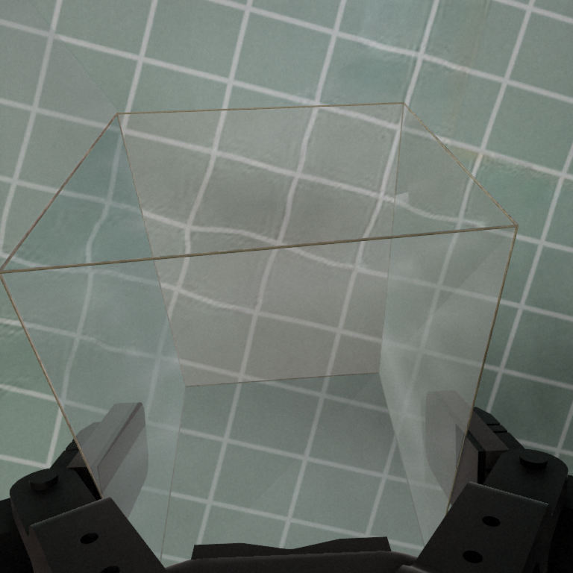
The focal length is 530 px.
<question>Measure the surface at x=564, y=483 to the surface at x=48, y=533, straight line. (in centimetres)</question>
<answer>8.7 centimetres</answer>
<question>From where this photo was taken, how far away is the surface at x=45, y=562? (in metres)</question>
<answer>0.074 metres</answer>
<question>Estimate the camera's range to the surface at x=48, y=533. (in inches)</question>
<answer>3.1 inches</answer>
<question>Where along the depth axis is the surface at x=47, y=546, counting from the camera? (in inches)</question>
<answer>3.0 inches</answer>
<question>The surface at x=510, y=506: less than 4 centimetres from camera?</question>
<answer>no</answer>
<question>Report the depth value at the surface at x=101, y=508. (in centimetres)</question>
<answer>8.4 centimetres</answer>
